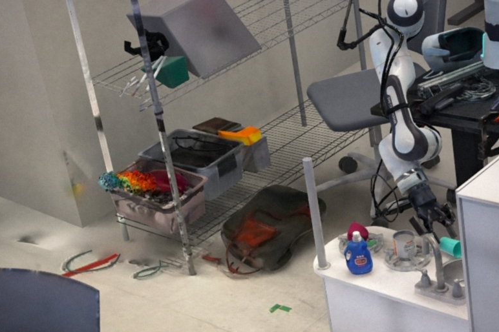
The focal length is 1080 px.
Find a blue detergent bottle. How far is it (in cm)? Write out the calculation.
Position in the image: (362, 256)
Edges: (345, 260), (370, 254)
Size in pixels = √((370 - 345)² + (260 - 254)²) = 26 px
Real size ≈ 7.4 cm
Distance = focal length × real size / size in pixels = 1080 × 7.4 / 26 = 307.4 cm
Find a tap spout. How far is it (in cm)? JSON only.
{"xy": [424, 241], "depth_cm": 292.3}
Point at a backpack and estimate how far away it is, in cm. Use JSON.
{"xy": [263, 221], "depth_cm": 415.0}
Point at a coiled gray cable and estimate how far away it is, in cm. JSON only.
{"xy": [491, 88], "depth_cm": 325.6}
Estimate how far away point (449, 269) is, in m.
3.057
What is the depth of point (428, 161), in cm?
455.9
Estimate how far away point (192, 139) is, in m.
4.582
